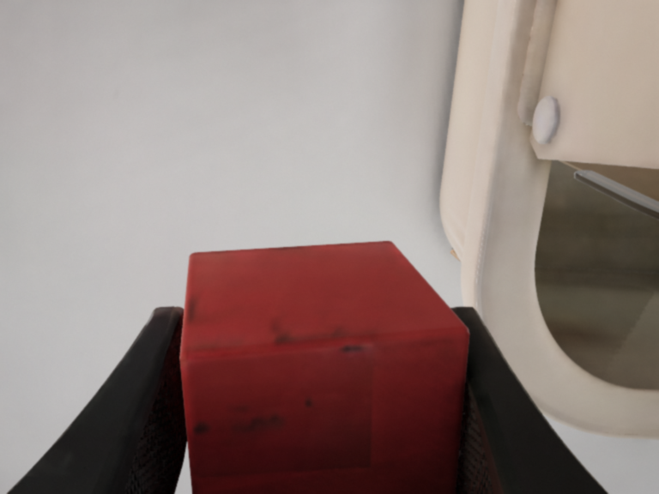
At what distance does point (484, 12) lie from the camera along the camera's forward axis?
0.868ft

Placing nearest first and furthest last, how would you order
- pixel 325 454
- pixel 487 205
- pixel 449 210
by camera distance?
pixel 325 454
pixel 487 205
pixel 449 210

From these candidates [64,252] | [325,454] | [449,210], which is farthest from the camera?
[64,252]

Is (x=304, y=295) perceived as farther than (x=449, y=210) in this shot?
No

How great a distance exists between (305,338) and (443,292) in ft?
0.901

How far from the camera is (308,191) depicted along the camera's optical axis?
1.122 feet

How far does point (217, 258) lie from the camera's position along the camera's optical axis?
0.446 feet

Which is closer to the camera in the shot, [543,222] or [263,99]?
[263,99]

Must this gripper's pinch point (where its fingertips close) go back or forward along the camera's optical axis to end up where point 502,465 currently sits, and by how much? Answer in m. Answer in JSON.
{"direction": "back", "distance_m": 0.041}

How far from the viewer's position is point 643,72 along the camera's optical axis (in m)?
0.144

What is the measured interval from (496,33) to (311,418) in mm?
153

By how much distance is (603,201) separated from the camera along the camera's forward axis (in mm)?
349

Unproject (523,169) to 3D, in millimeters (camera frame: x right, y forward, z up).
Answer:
(67, 205, 27)

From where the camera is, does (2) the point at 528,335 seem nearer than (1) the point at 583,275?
Yes

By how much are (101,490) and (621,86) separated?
147 millimetres

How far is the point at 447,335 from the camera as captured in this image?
10.3 centimetres

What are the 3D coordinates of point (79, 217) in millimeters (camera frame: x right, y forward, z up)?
(-142, 340, 17)

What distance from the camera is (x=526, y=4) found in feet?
0.619

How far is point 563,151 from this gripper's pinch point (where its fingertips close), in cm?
10.0

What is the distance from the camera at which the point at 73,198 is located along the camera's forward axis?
1.104 ft

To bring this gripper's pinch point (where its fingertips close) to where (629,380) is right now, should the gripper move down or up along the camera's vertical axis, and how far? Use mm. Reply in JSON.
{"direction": "down", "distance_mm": 37}

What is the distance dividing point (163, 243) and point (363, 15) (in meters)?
0.169

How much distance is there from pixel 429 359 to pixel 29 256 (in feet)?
1.009

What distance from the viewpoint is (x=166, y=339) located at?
0.117 m

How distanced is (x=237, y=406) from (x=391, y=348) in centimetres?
2.8

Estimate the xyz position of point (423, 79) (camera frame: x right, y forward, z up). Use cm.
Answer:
(5.1, 32.7, 9.2)

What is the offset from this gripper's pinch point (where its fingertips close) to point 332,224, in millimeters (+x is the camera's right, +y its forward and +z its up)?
(5, 217, 33)
